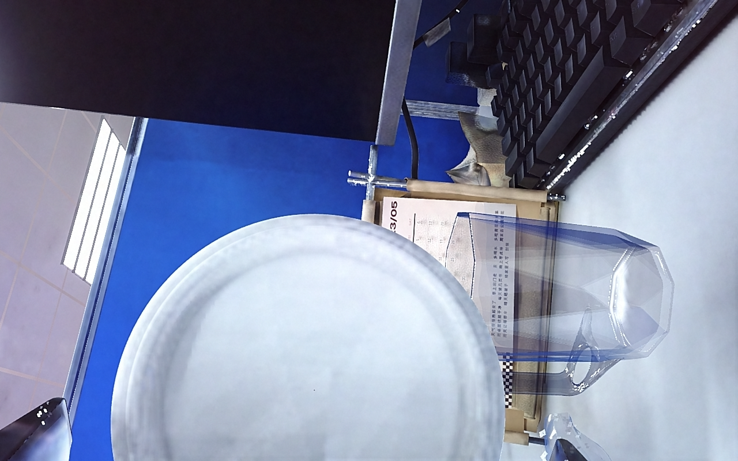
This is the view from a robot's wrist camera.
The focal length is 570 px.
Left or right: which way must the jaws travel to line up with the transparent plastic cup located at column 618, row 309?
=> Right, as far as I can tell.
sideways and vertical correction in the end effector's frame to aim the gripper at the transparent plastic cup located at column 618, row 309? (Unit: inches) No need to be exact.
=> Go 5 inches right and 3 inches down.
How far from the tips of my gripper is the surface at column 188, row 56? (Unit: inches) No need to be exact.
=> I estimate 14 inches.
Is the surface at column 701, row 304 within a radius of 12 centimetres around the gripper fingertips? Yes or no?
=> No
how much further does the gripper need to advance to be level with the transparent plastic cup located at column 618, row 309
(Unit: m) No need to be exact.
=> Something like 0.16 metres.
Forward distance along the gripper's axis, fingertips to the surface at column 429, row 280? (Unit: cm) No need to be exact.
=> 2 centimetres in the pointing direction.
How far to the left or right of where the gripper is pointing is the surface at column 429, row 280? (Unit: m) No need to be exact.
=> It comes to 0.02 metres right.
